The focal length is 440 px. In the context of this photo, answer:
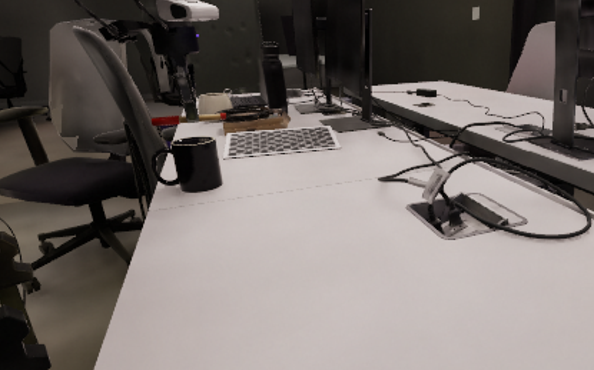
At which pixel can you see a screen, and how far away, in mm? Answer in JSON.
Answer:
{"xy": [307, 37], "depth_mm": 1667}

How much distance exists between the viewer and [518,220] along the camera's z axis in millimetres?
633

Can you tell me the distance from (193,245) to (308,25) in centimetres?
111.3

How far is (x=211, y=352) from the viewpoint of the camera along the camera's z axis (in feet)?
1.511

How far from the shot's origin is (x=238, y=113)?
1.622 m

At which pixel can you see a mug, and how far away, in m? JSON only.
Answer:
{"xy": [193, 157], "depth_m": 0.930}

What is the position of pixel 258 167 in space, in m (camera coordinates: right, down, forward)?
(-0.060, -0.036, 1.091)

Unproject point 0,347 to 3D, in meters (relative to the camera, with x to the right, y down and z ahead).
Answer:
(-0.209, 0.126, 0.400)

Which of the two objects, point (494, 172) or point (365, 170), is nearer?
point (494, 172)

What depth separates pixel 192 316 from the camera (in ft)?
1.729

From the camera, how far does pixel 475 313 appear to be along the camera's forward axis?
439 mm

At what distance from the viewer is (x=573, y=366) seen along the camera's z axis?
34.2 cm

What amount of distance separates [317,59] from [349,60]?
0.823 feet

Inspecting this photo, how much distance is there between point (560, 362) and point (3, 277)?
59.9 cm

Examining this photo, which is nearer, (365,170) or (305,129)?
(365,170)

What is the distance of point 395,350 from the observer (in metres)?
0.409

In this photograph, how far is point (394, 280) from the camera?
528mm

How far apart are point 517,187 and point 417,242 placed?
30.8 centimetres
